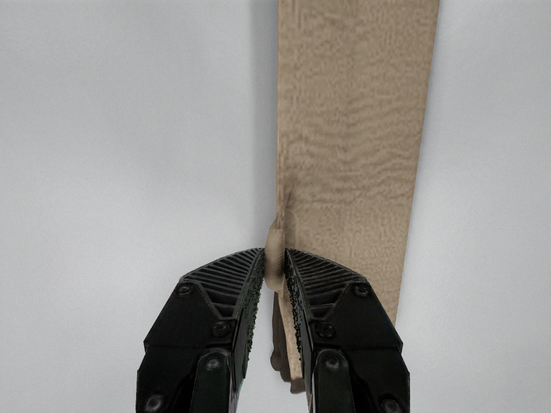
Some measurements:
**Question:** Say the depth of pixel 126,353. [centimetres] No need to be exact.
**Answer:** Approximately 21 centimetres.

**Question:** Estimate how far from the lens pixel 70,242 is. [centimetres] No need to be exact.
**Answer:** Approximately 19 centimetres.

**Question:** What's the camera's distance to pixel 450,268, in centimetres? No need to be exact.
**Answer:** Approximately 19 centimetres.

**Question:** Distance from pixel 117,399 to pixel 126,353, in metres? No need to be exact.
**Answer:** Approximately 0.05 metres.

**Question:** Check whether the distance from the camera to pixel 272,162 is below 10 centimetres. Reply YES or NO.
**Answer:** NO.

